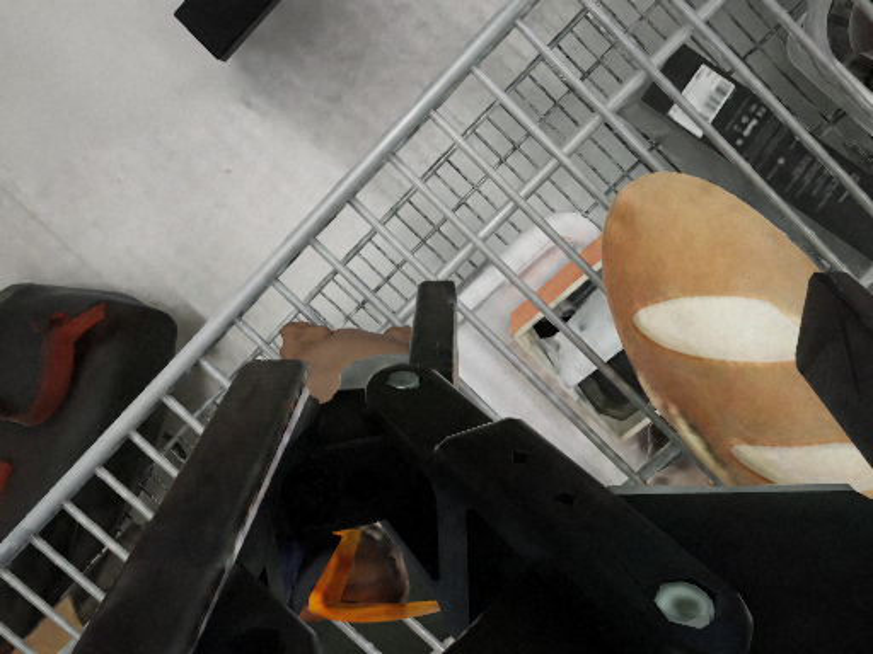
In the left-right direction, the surface at x=406, y=254 is displaced from the claw by 5.3 centimetres left.
Straight-line range from the fingertips to the surface at x=481, y=45: 12.4 centimetres.
The in-plane displacement between the gripper axis and the surface at x=391, y=581 amounts to 5.6 centimetres left and 13.0 centimetres down.
To be level with the surface at x=391, y=581, the gripper must still advance 4.8 centimetres.
